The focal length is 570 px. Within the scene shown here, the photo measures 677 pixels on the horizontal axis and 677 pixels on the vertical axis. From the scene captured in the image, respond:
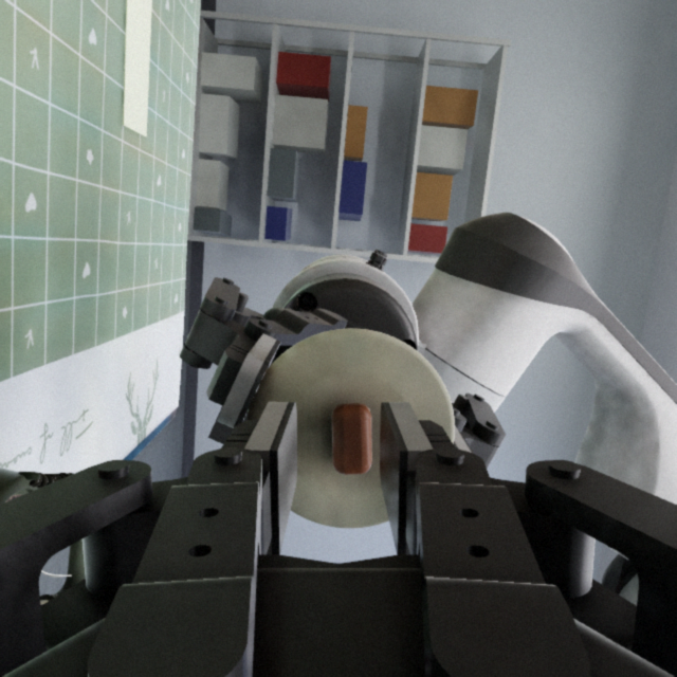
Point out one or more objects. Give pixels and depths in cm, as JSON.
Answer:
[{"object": "cream bookmark", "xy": [136, 13], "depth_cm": 57.5}]

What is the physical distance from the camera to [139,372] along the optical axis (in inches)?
27.09

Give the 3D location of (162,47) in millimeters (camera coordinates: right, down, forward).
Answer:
(-204, -338, 666)

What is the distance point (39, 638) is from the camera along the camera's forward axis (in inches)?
3.11

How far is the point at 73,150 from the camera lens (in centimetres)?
47.5

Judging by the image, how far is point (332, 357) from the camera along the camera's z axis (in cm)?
16.1

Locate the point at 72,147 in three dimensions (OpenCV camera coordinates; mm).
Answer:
(-219, -157, 473)

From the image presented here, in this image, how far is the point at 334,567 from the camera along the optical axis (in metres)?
0.072

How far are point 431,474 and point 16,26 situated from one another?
432 mm

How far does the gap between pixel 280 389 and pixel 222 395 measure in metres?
0.018

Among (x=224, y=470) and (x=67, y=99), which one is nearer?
(x=224, y=470)

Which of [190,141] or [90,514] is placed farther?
[190,141]

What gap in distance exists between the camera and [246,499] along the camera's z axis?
76mm

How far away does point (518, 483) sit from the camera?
10.4 cm

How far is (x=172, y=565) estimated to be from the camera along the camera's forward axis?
60 mm

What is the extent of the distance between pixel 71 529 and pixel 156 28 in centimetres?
69.1

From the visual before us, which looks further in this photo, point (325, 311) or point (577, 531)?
point (325, 311)
